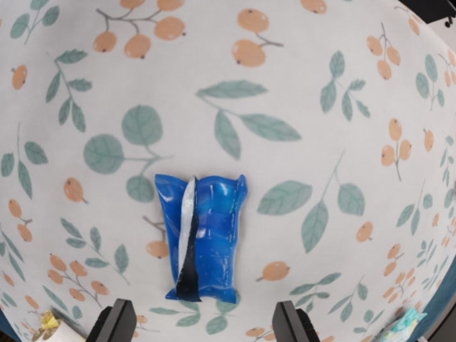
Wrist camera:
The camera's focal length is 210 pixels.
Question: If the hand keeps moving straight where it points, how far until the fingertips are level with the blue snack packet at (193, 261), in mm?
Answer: approx. 42 millimetres

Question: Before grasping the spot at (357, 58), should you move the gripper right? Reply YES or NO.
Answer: YES

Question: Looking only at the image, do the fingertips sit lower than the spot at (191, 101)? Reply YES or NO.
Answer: YES

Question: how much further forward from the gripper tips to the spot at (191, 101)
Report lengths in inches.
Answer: approx. 2.7 inches

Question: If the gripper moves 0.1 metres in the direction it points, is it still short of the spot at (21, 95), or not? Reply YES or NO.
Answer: NO

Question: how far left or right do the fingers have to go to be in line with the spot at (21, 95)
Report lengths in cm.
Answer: left: 17.2 centimetres

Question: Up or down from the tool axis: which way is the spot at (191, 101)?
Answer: up

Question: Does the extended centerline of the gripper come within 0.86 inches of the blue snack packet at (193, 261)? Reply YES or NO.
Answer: YES

